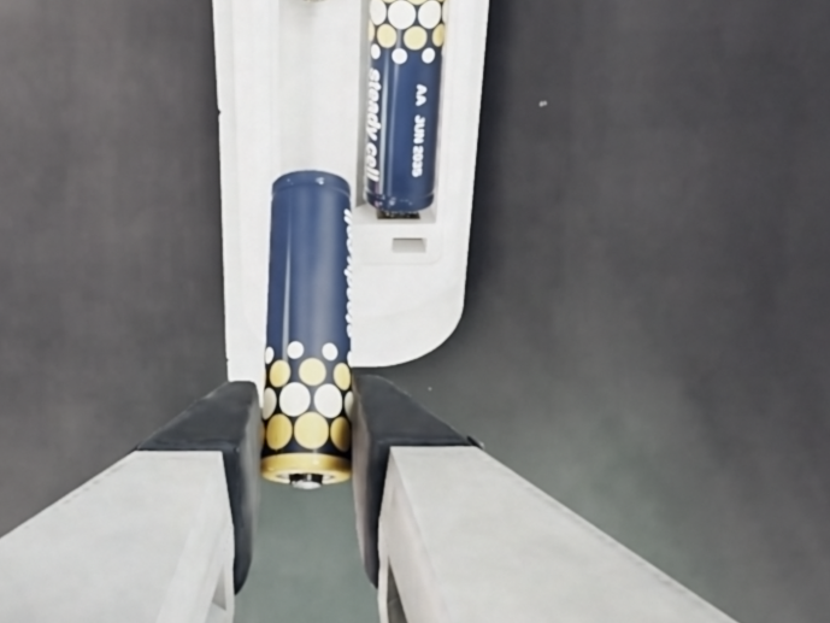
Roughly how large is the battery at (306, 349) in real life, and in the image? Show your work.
Actual span ≈ 5.1 cm
Edges: (306, 168), (306, 486)
Apparent span = 486 - 168 = 318 px
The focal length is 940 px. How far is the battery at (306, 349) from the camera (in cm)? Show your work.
Depth = focal length · actual span / apparent span = 940 · 5.1 / 318 = 15.1 cm
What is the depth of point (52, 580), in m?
0.084
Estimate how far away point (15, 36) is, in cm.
18.8
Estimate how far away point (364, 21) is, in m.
0.178
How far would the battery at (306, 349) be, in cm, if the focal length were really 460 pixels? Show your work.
Depth = focal length · actual span / apparent span = 460 · 5.1 / 318 = 7.4 cm
